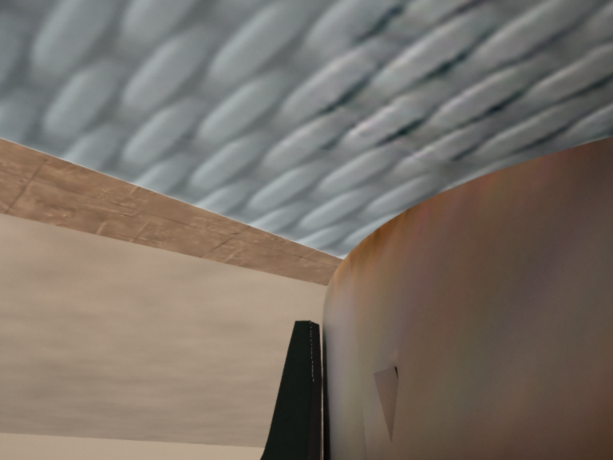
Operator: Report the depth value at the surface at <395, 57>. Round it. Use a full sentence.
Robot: Looking through the camera, the surface at <395, 57> is about 11 centimetres away.
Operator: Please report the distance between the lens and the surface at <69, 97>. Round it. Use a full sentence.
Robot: The distance from the camera to the surface at <69, 97> comes out to 12 centimetres.
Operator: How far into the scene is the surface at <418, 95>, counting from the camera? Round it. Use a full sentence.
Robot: Measured from the camera, the surface at <418, 95> is 12 centimetres away.
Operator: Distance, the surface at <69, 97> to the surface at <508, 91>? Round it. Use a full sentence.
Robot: In the real scene, the surface at <69, 97> and the surface at <508, 91> are separated by 8 centimetres, point to point.
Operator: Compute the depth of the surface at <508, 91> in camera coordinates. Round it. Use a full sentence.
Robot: In this image, the depth of the surface at <508, 91> is roughly 12 centimetres.
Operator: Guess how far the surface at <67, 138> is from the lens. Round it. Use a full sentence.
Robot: From the viewpoint of this photo, the surface at <67, 138> is 13 centimetres away.
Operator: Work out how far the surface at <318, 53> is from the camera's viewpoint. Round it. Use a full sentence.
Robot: Along the camera's viewing axis, the surface at <318, 53> is 11 centimetres out.
